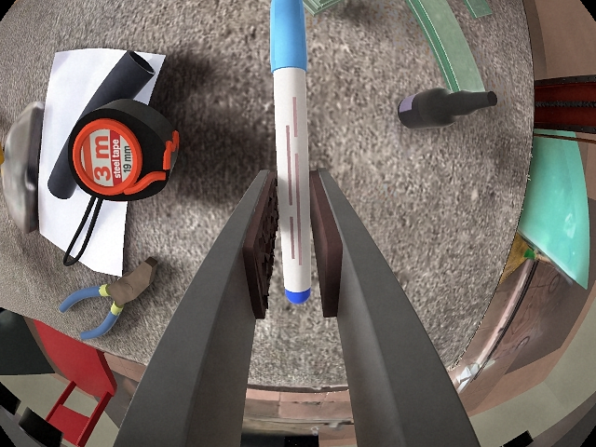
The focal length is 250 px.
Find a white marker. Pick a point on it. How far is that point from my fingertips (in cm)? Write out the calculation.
Where the fingertips would meet: at (294, 194), depth ≈ 9.6 cm
White marker: at (283, 70), depth ≈ 7.2 cm
Forward = object depth − fingertip depth = 7.2 − 9.6 = -2.4 cm
Right of the fingertips ≈ -0.3 cm
Down from the fingertips ≈ -4.0 cm
Straight-line distance = √(forward² + right² + down²) = √((-2.4)² + (-0.3)² + (-4.0)²) = 4.7 cm
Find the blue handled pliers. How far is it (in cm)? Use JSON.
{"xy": [131, 278], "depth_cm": 18.9}
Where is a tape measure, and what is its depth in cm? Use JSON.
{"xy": [105, 141], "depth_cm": 11.2}
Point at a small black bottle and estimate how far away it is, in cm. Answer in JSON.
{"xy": [458, 103], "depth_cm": 9.6}
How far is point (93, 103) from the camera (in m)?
0.12
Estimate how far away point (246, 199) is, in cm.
6.4
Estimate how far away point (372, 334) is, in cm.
2.5
